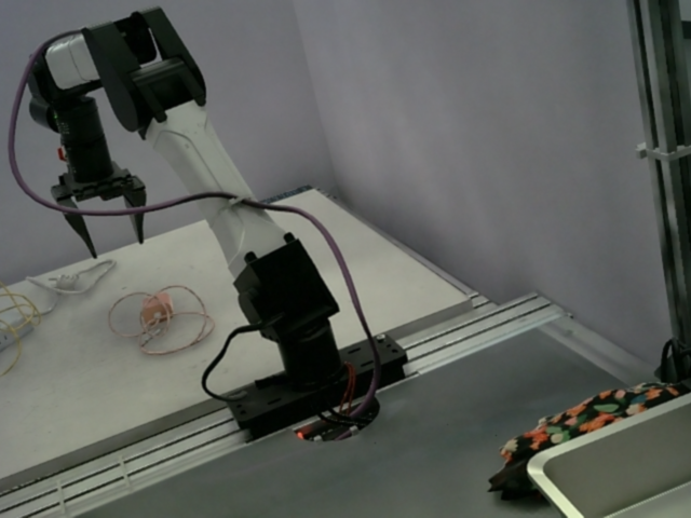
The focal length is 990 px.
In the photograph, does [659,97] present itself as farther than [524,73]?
No

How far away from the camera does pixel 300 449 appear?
1007 millimetres

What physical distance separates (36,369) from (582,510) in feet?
2.787

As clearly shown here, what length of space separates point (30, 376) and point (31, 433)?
177mm

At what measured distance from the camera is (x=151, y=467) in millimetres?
1053

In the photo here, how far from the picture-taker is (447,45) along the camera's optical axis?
1.213m

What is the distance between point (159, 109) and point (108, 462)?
1.281 ft

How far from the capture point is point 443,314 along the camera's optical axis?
4.040ft

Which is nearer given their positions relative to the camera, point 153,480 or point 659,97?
point 659,97

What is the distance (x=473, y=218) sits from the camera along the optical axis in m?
1.326

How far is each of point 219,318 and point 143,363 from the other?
5.11 inches

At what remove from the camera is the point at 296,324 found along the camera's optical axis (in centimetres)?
105.5

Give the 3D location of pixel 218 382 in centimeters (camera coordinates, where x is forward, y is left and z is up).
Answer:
(119.5, 15.4, -15.0)

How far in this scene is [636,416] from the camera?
0.797m

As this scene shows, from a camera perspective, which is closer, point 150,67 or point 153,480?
point 153,480

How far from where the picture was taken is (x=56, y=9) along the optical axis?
65.83 inches

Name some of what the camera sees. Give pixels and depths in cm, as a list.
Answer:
- white power cord (65,285): 161.1 cm

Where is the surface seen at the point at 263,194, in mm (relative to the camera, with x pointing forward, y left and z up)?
(1893, 156, 123)
